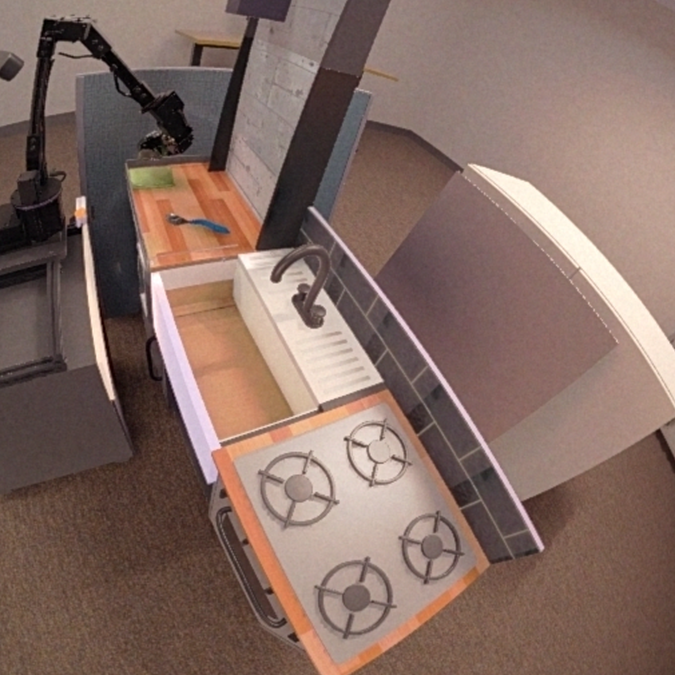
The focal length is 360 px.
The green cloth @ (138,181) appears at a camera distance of 0.664m.
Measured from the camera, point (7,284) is 0.445m away.
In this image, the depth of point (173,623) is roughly 0.578m.
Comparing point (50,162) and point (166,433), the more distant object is point (50,162).
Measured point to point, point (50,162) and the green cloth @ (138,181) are 1.640m apart.
